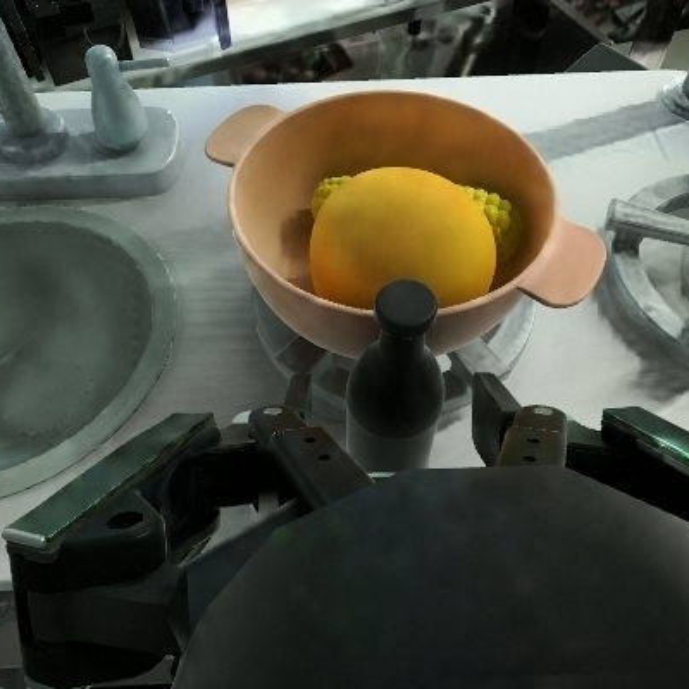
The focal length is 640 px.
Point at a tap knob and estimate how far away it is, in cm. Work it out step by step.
Position in the image: (124, 105)
Edges: (111, 147), (127, 60)
Size in pixels = sqrt((127 - 111)^2 + (147 - 60)^2) = 88 px
Physical size ≈ 4.5 cm
Depth = focal length * physical size / size in pixels = 640 * 4.5 / 88 = 32.7 cm
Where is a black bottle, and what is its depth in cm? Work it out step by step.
Position in the image: (397, 405)
Edges: (350, 376), (442, 376)
Size in pixels = 442 - 350 = 92 px
Physical size ≈ 2.8 cm
Depth = focal length * physical size / size in pixels = 640 * 2.8 / 92 = 19.5 cm
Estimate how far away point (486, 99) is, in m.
0.395
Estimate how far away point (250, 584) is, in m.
0.066
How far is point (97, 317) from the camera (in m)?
0.353
